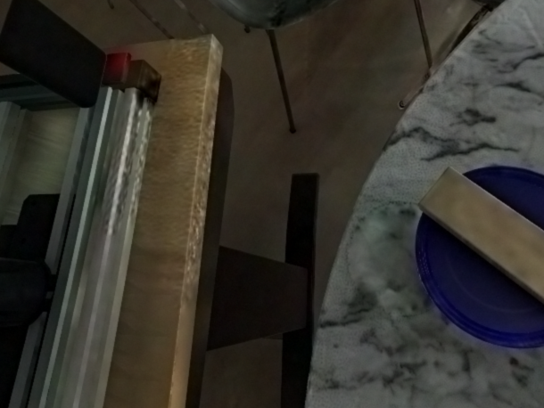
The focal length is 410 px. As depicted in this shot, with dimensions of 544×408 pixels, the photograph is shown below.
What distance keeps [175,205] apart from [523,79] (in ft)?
1.191

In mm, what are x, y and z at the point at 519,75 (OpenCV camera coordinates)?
(221, -114, 327)

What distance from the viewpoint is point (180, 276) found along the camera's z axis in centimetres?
43.1

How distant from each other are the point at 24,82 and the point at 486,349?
57.3 centimetres

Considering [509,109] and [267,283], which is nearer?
[509,109]

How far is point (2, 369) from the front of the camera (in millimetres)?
433

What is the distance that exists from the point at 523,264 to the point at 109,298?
0.381 meters

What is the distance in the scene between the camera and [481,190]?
18.6 cm

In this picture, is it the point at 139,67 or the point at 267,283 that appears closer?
the point at 139,67

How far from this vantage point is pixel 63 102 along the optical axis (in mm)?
520

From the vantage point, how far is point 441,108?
0.345 metres

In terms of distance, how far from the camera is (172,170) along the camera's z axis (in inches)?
18.21

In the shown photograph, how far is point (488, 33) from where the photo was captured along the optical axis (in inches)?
13.53

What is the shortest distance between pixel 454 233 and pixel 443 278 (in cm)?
2.4

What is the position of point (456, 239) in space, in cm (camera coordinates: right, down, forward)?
(9.5, 1.7, 20.2)

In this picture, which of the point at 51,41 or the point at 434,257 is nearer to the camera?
the point at 434,257

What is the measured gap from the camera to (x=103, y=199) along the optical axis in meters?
0.438
